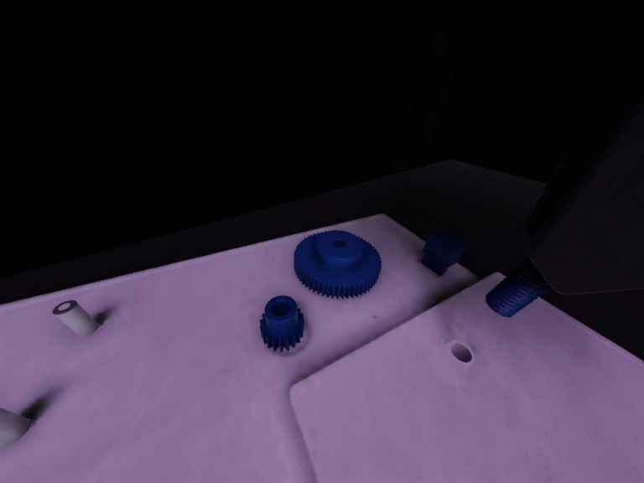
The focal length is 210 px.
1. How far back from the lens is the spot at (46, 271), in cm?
14.4
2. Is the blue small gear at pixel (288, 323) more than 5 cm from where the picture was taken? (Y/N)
Y
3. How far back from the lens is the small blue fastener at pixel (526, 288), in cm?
5.4
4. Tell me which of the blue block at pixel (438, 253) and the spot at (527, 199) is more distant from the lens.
spot at (527, 199)
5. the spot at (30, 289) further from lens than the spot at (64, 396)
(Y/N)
Y
